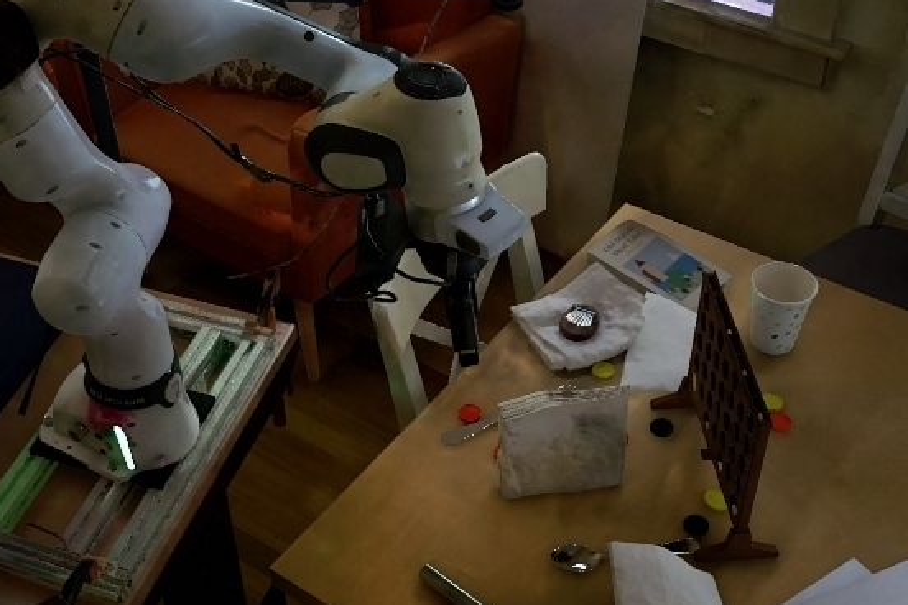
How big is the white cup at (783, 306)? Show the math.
True size ≈ 12.9 cm
Edges: (783, 263), (783, 353)
Size in pixels = 353 - 263 = 90 px
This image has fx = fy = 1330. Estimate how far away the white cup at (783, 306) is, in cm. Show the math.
Depth = focal length × true size / size in pixels = 1330 × 12.9 / 90 = 190.6 cm
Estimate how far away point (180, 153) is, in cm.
287.0
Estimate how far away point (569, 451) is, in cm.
168.2
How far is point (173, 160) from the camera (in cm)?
285.7
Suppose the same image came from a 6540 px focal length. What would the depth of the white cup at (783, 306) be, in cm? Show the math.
Depth = focal length × true size / size in pixels = 6540 × 12.9 / 90 = 937.4 cm
